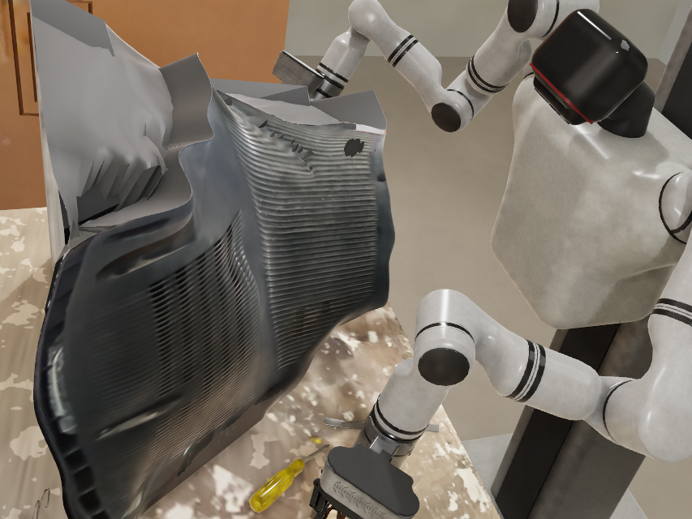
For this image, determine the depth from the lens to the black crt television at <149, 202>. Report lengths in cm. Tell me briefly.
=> Somewhere near 77.5 cm.
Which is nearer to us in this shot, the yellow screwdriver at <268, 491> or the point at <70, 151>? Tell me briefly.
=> The point at <70, 151>, I think.
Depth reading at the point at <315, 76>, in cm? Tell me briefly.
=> Looks like 129.2 cm.
